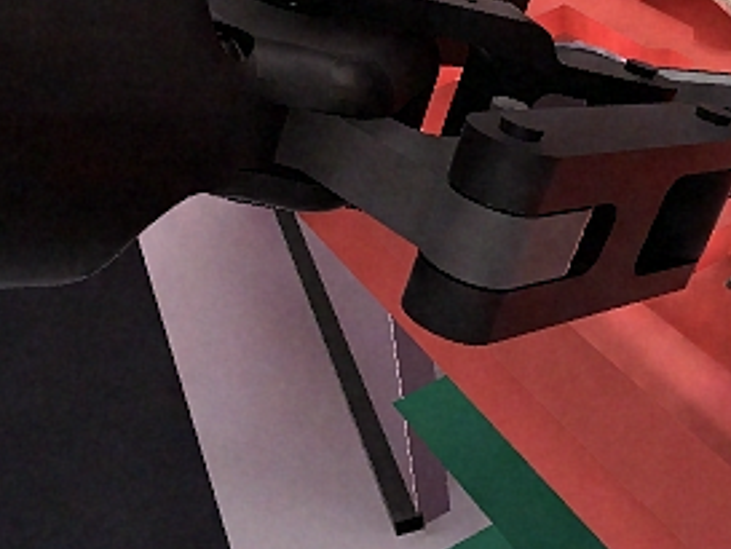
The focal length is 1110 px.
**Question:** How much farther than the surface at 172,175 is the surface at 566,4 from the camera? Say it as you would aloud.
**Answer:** twenty-three centimetres

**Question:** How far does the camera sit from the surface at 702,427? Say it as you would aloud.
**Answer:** twenty-three centimetres

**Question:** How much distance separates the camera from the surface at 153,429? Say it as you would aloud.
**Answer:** forty-eight centimetres

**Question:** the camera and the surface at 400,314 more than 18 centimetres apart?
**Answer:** yes

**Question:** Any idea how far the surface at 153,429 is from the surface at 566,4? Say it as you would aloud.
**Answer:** twenty-five centimetres

